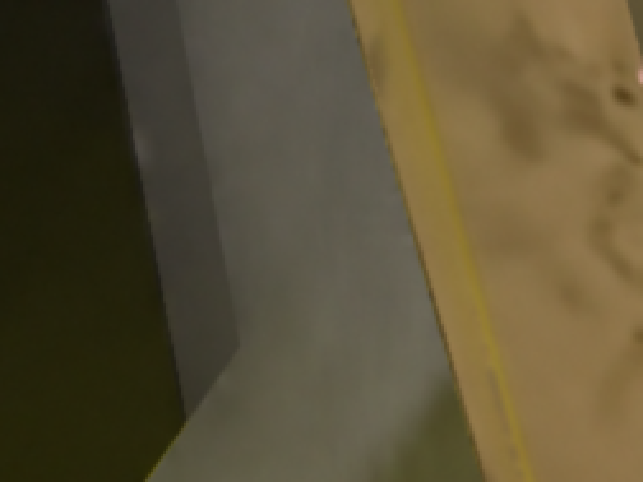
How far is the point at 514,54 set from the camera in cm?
16.2

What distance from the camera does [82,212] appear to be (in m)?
0.703

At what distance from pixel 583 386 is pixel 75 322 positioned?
0.561m

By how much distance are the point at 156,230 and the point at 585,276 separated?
56.4 cm

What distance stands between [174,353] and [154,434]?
0.124ft

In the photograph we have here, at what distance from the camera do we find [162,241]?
72.6 cm

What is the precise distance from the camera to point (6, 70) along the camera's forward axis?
2.292 feet

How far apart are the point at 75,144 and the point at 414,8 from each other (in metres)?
0.551

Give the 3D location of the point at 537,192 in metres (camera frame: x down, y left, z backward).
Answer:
(-0.005, -0.023, -0.163)

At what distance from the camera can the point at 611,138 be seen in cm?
16.2

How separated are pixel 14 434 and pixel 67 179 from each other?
0.387 feet

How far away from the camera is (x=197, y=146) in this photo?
884 millimetres

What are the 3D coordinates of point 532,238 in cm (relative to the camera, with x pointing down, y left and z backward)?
(0.0, -2.2, -16.4)

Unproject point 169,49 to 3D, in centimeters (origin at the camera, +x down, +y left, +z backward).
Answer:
(-10.3, 8.1, -84.4)

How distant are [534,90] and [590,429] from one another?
1.43 inches

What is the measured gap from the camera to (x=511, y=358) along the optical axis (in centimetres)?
16.5

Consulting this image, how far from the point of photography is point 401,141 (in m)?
0.164

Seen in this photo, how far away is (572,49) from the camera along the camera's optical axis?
16.1 cm
